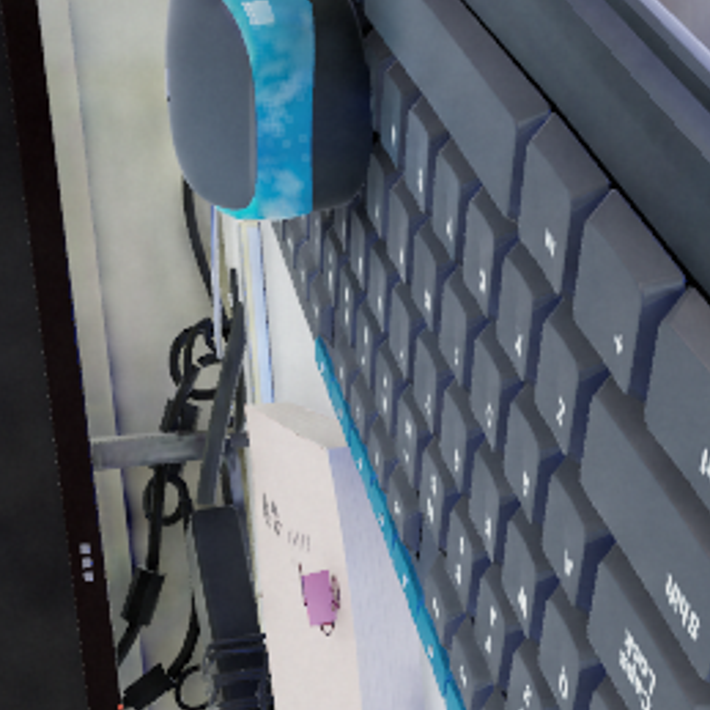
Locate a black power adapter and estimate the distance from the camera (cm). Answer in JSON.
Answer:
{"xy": [231, 607], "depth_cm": 67.0}

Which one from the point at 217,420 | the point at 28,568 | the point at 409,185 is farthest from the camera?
the point at 217,420

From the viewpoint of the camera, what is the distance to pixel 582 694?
18.8 cm

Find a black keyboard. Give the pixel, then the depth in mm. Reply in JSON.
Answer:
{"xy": [637, 313], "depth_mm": 157}

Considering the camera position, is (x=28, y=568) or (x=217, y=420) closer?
(x=28, y=568)

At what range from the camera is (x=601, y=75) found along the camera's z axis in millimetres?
174

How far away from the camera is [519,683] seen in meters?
0.214

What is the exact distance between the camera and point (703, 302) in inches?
5.90

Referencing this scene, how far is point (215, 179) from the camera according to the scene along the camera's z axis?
297 mm

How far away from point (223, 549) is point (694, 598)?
546 millimetres

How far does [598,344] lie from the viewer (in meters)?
0.170

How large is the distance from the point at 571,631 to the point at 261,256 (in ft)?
1.389

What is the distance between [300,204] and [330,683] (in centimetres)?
18.3

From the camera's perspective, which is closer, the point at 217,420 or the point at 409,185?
the point at 409,185

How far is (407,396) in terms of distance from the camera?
0.905 feet

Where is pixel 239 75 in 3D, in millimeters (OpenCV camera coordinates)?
(-23, -55, 279)

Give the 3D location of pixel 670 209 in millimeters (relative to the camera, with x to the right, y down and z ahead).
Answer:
(36, -16, 157)

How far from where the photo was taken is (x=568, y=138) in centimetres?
18.4

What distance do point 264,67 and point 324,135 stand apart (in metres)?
0.018
